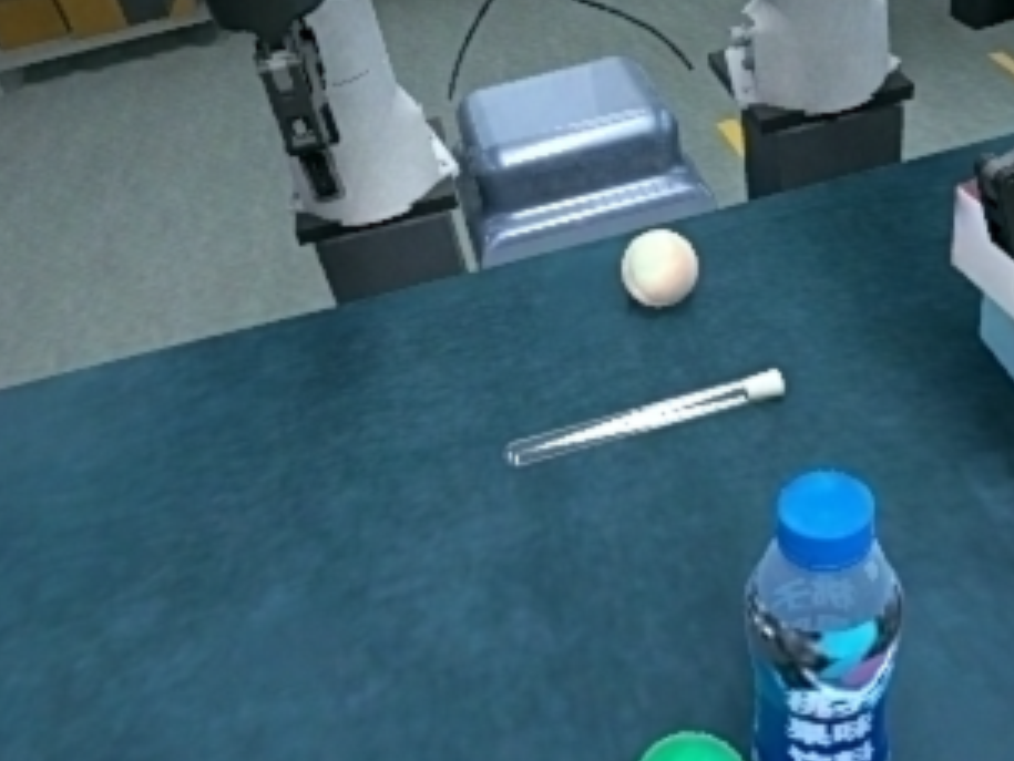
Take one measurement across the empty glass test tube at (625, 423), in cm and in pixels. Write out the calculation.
Physical size ≈ 19.8 cm
Opposite edges: (505, 457), (764, 385)
Size in the image = √((764 - 505)² + (457 - 385)²) = 269 px
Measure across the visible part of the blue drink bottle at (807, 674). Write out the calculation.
Physical size ≈ 6.0 cm
Opposite edges: (754, 674), (890, 674)
Size in the image = 890 - 754 = 136 px
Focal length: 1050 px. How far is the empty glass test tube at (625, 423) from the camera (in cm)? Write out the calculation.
Depth = focal length · physical size / size in the image = 1050 · 19.8 / 269 = 77.3 cm
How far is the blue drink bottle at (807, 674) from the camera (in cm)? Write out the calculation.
Depth = focal length · physical size / size in the image = 1050 · 6.0 / 136 = 46.3 cm
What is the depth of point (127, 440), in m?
0.876
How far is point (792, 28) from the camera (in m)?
1.068
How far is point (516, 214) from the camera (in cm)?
114.5
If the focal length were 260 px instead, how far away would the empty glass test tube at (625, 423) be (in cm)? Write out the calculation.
Depth = focal length · physical size / size in the image = 260 · 19.8 / 269 = 19.1 cm
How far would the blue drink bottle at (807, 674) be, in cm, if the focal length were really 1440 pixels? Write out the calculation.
Depth = focal length · physical size / size in the image = 1440 · 6.0 / 136 = 63.5 cm
